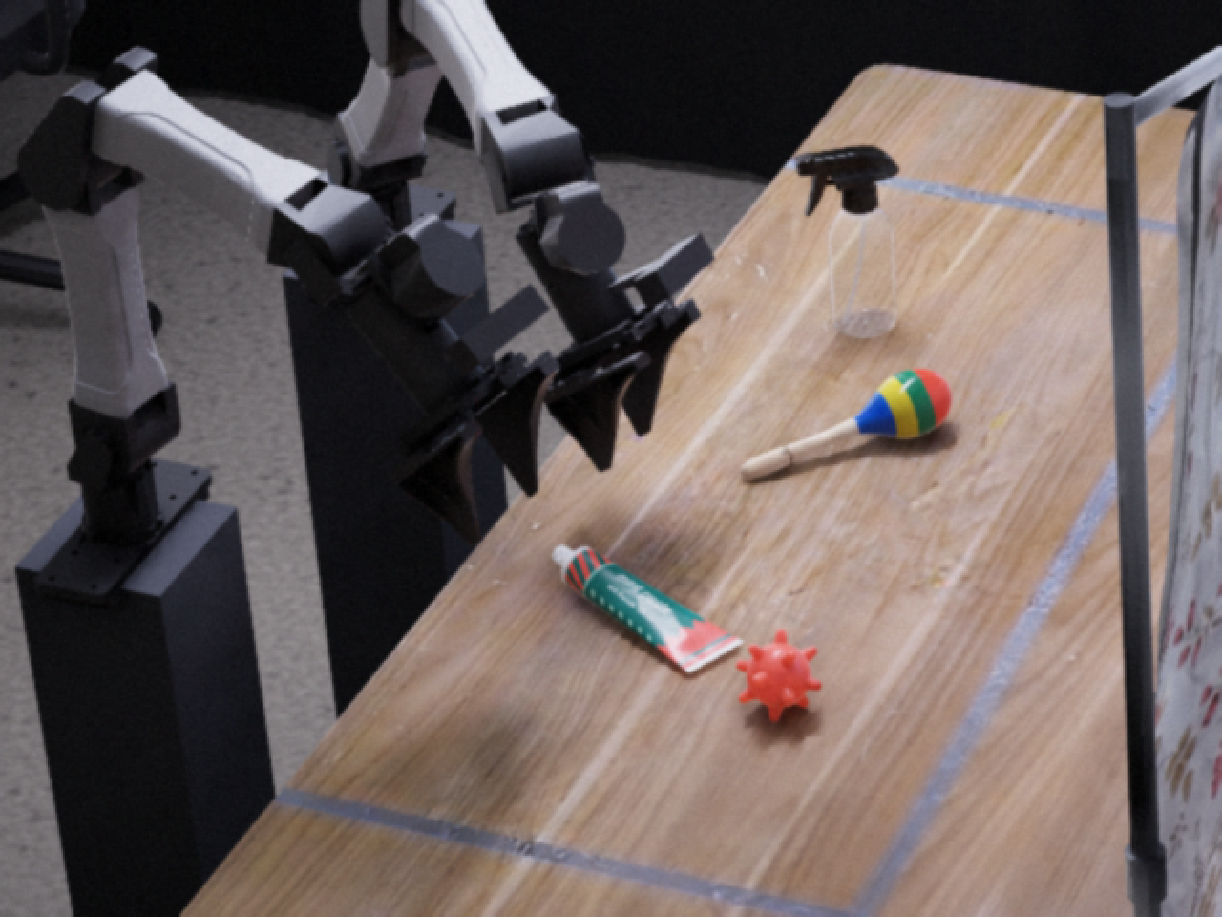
How much jaw opening does the clear spray bottle located at x=858, y=308 require? I need it in cm. Spell it out.
six centimetres

How distant is the multicoloured maraca located at x=917, y=407 from the clear spray bottle located at x=858, y=308? I need it in cm. Spell it out.
eighteen centimetres

the depth at the multicoloured maraca located at x=917, y=407? I need it in cm. Spell it out.
three hundred seventy-eight centimetres

